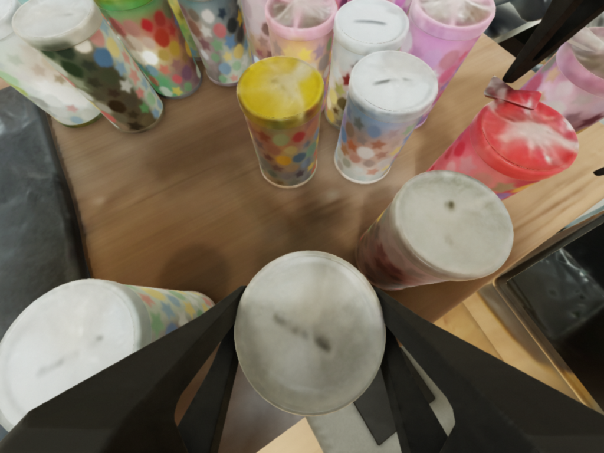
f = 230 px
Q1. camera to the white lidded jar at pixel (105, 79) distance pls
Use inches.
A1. Maybe 8.1 inches.

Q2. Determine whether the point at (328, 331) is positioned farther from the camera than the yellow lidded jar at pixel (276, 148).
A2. no

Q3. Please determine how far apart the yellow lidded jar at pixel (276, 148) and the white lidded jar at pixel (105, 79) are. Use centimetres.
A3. About 17.6 centimetres, straight-line.

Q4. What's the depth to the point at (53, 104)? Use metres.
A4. 0.235 metres.

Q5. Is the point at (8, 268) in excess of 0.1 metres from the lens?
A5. yes

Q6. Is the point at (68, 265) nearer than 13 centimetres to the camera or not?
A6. no

